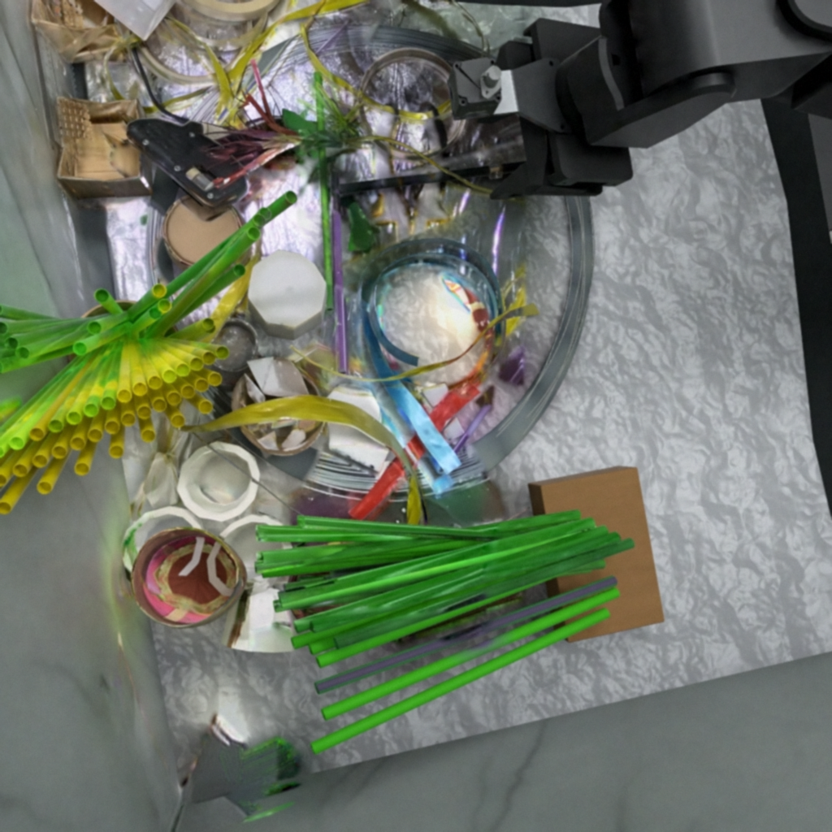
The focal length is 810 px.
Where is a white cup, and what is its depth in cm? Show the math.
Pixel: (213, 500)
Edge pixels: (182, 466), (243, 511)
Size in the image = sqrt((243 - 182)**2 + (511 - 466)**2) = 76 px
Real size ~ 5.3 cm
Depth = focal length * real size / size in the image = 810 * 5.3 / 76 = 56.5 cm
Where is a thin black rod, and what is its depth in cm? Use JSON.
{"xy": [421, 179], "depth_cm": 62.7}
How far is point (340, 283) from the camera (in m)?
0.617
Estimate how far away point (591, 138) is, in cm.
48.1
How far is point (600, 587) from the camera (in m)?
0.566
